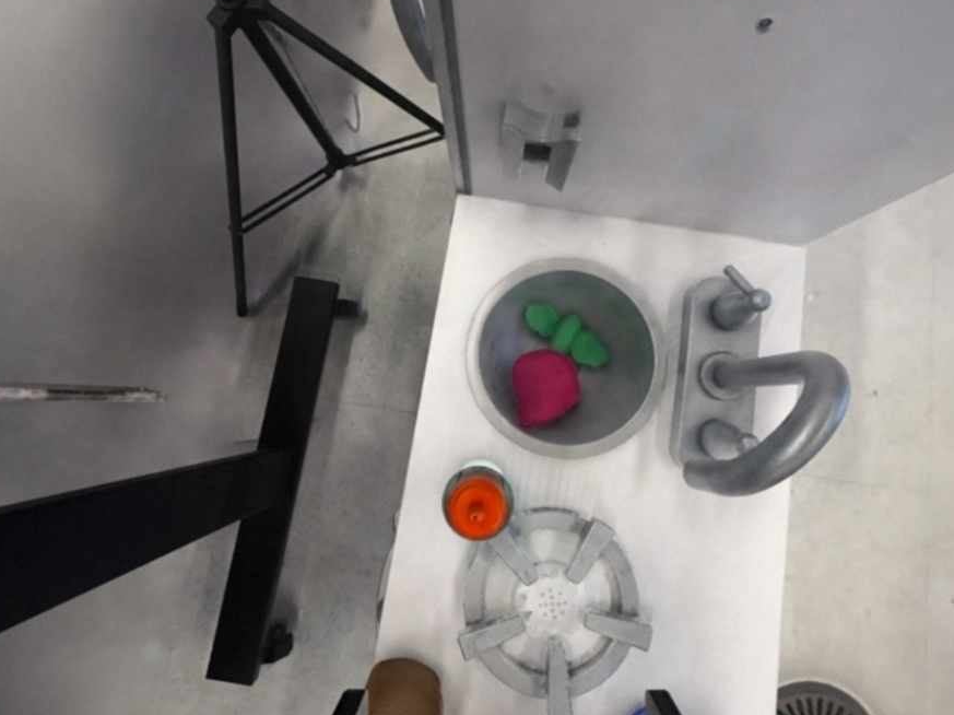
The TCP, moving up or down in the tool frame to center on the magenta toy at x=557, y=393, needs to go 92 millimeters up.
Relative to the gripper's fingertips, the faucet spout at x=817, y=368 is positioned 160 millimeters to the right, 109 millimeters up and 71 millimeters forward.
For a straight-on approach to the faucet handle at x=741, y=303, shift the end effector 176 millimeters to the right and 158 millimeters up.
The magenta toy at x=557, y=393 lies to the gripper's right.
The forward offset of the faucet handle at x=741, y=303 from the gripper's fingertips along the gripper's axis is 172 millimeters.
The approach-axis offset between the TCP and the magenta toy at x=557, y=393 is 229 millimeters.
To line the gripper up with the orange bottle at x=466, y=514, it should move 20 millimeters to the left and 24 millimeters up.
